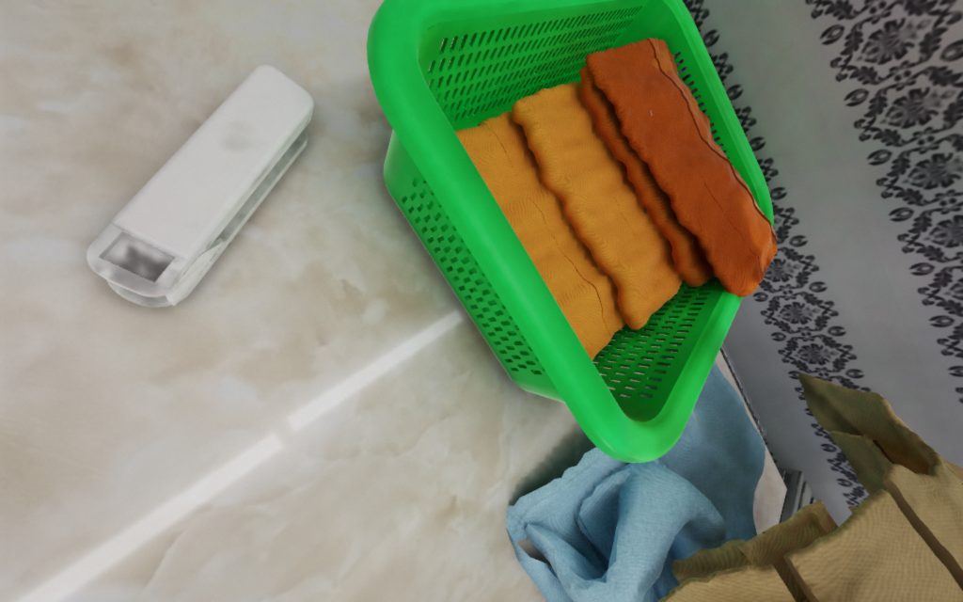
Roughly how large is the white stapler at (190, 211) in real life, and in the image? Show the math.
Physical size ≈ 12.2 cm
Opposite edges: (118, 293), (300, 87)
Size in pixels = √((300 - 118)² + (293 - 87)²) = 275 px
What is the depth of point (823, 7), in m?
0.32
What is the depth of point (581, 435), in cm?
29.8
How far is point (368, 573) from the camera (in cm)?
19.2
